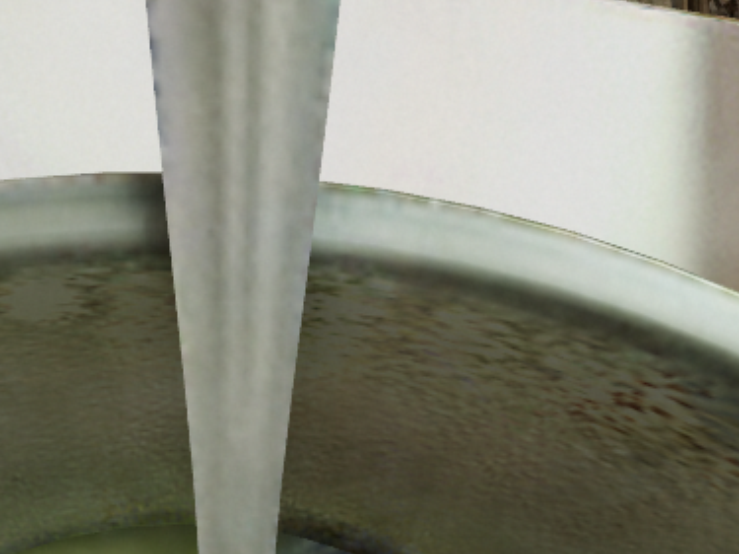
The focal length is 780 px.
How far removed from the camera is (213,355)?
0.293 ft

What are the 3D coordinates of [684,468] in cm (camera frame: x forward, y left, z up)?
(12.1, -4.6, -2.9)

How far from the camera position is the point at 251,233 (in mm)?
86

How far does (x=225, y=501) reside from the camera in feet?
0.309

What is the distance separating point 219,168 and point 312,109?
0.038 ft

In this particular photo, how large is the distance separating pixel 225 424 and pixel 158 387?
0.131ft

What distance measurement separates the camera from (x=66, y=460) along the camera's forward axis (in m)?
0.138

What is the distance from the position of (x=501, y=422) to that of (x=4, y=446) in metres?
0.087

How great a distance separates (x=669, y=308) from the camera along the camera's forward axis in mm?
95

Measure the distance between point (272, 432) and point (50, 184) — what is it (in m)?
0.039

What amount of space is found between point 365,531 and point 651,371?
0.079 meters

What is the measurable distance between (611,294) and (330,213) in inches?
1.32

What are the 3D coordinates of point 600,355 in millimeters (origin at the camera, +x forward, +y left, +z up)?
(100, -28, -10)

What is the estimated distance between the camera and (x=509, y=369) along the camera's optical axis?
4.45 inches

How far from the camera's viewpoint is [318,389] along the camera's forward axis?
0.129 meters

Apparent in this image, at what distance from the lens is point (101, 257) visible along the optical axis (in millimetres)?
88

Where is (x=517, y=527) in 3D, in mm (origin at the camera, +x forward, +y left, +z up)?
(149, -28, -48)

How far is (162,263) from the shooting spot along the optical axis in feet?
0.293
